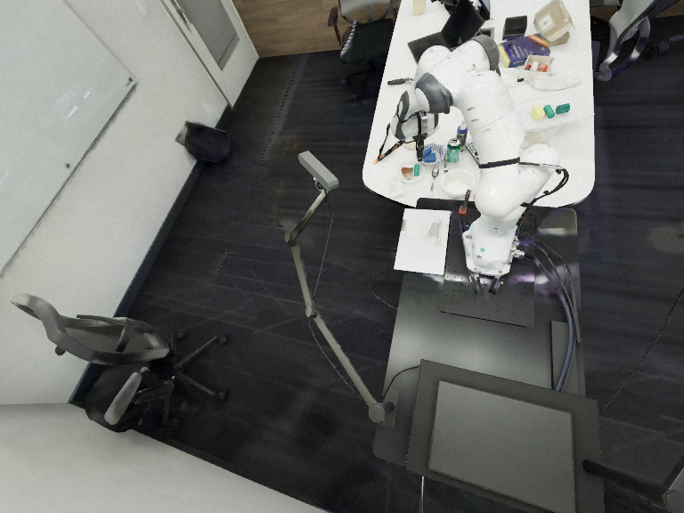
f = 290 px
> is the dark grey slab near 587,432 behind the white rectangular sheet near 425,237 depth-wise
No.
> is the dark grey panel near 496,432 behind the chair near 637,17 depth-wise
No.
> is the surface at 325,396 behind the surface at 498,280 depth-wise
Yes.
> is the surface at 377,111 behind the surface at 610,148 depth-wise
No.
> is the surface at 479,337 behind the surface at 336,334 depth-wise
No.
> What distance separates the surface at 304,191 from the camera? Roughly is fine. Write numbers in words.
Two hundred sixty-seven centimetres.
